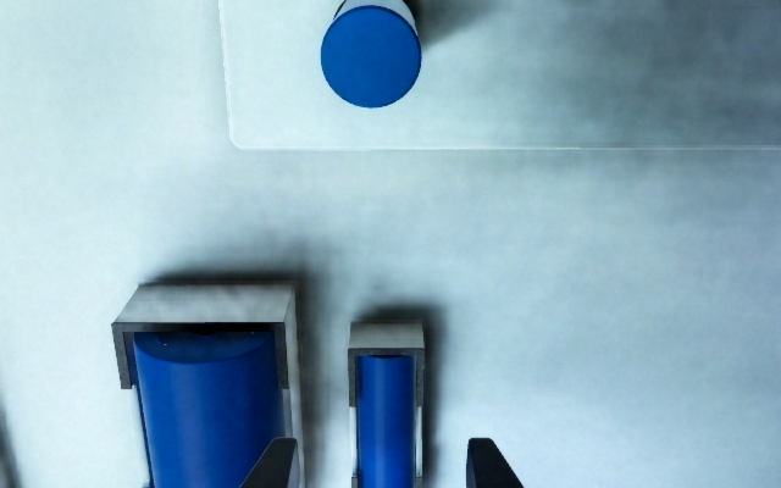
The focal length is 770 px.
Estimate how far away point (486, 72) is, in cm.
15.8
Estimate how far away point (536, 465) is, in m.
0.213
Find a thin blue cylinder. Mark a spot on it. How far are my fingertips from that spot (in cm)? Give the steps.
Where the fingertips would meet: at (382, 456), depth ≈ 13.9 cm
Thin blue cylinder: at (376, 444), depth ≈ 19.3 cm
Ahead = object depth - fingertip depth = 19.3 - 13.9 = 5.4 cm
Right of the fingertips ≈ -0.2 cm
Down from the fingertips ≈ 1.2 cm
Distance = √(ahead² + right² + down²) = √(5.4² + (-0.2)² + 1.2²) = 5.5 cm
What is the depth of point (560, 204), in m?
0.184
